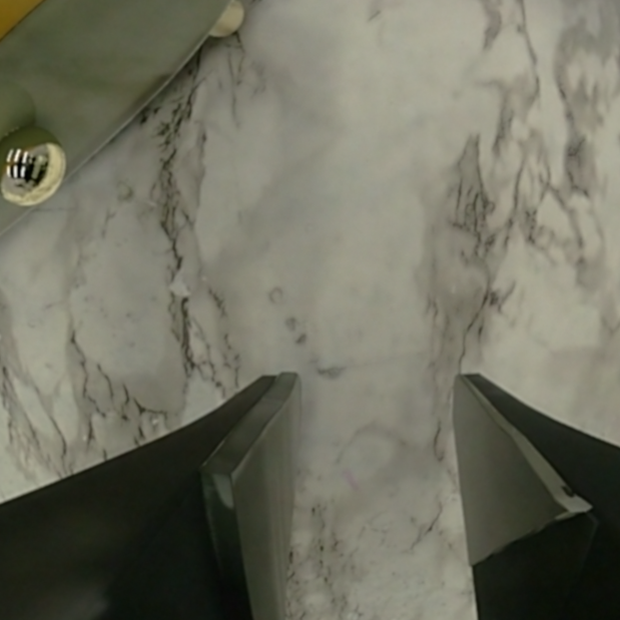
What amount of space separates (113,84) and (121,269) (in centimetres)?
7.3

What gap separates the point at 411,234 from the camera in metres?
0.173

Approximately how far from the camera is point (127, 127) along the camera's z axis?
16.4 centimetres

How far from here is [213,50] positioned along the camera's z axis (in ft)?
0.527

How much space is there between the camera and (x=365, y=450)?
186mm

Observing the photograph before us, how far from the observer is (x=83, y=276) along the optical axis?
0.563 feet

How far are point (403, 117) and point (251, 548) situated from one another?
15.9 centimetres

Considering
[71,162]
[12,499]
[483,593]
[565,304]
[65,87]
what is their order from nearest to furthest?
[12,499]
[483,593]
[65,87]
[71,162]
[565,304]

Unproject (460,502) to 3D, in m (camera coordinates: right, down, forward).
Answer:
(0.066, 0.089, 0.191)

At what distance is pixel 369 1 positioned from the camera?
0.159 meters

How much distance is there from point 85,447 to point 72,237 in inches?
3.50

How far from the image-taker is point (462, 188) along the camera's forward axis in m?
0.171

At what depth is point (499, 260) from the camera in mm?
176

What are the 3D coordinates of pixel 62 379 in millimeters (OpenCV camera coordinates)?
(-105, 31, 177)

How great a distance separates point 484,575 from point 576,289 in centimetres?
15.1

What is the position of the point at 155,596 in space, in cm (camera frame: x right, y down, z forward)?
(-1.5, 2.8, 3.7)

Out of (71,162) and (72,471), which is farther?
(72,471)

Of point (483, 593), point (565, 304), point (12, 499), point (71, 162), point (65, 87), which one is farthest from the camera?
point (565, 304)

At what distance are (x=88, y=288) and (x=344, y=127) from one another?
11.9 cm

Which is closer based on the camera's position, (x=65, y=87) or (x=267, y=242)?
(x=65, y=87)

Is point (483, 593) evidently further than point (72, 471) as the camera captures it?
No

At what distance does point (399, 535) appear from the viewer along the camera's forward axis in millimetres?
193
